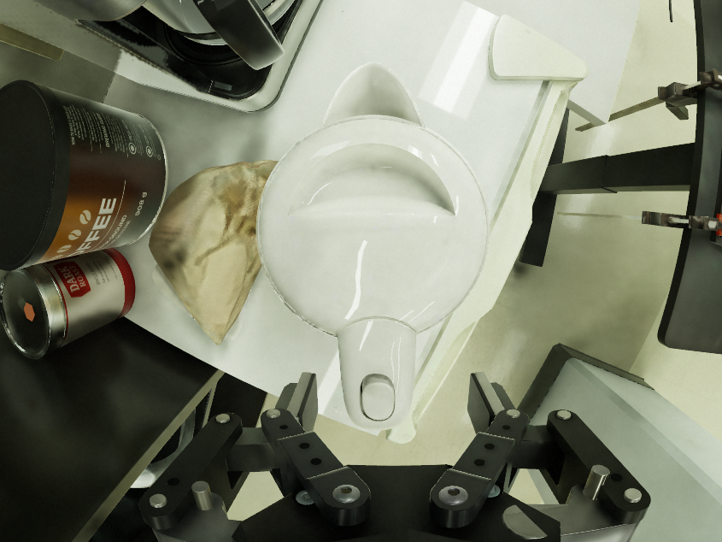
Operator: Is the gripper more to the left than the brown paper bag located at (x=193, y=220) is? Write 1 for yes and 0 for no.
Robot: 0
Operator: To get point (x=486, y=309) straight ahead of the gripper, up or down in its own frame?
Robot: For pointing at point (x=486, y=309), the required vertical shift in the gripper's own frame is down.
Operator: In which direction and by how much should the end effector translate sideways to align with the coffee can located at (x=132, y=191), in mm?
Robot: I need to move sideways to line up with the coffee can located at (x=132, y=191), and the move is 242 mm to the left.
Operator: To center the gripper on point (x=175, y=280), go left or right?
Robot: For alignment with point (x=175, y=280), the direction of travel is left.
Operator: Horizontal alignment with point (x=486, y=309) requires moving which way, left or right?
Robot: With the gripper as reference, point (x=486, y=309) sits to the right.
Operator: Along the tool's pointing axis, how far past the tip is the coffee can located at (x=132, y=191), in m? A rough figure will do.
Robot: Depth-wise, along the approach, the coffee can located at (x=132, y=191) lies in front of the fingers by 0.13 m.
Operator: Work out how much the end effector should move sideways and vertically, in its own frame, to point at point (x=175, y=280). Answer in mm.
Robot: The alignment correction needed for point (x=175, y=280) in the tool frame is 193 mm to the left and 27 mm up.
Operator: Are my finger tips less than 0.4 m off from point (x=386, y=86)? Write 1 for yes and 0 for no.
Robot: 1
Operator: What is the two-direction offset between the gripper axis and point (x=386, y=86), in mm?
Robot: The alignment correction needed for point (x=386, y=86) in the tool frame is 3 mm to the left and 149 mm up.
